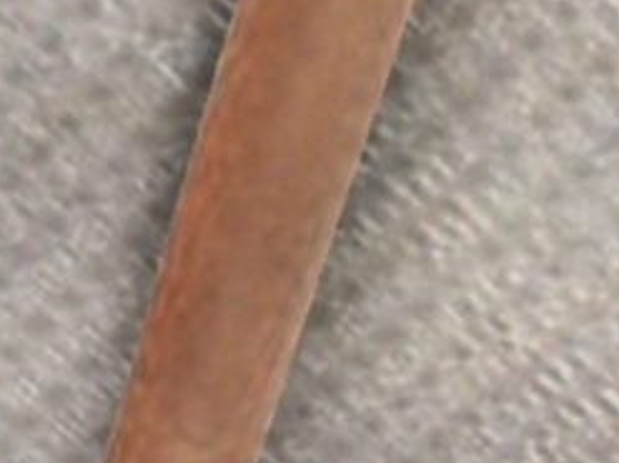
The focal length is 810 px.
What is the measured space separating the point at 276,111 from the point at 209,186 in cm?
1.6

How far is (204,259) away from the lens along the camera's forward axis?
12.8 cm

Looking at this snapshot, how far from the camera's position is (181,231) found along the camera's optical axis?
0.130m

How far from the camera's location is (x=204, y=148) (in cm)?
12.6

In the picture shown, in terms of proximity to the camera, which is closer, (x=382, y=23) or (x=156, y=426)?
(x=382, y=23)

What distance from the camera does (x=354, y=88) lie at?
0.389 feet

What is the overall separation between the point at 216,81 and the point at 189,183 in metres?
0.016

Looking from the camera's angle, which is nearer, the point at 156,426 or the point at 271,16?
the point at 271,16

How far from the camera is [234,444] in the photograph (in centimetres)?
13.9

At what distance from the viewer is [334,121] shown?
0.120 metres

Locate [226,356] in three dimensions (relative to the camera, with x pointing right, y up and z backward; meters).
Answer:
(-0.012, -0.019, -0.132)

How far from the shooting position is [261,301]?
0.423ft

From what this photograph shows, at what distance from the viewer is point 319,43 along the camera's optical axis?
0.114 m

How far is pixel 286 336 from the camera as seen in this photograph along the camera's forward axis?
0.445 ft

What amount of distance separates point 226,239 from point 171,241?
12 mm

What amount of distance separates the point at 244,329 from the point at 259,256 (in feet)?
0.040

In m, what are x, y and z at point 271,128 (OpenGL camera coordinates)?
(-0.005, 0.015, -0.119)

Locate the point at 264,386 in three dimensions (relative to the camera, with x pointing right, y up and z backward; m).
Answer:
(-0.007, -0.025, -0.137)

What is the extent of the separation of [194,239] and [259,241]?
0.010 m
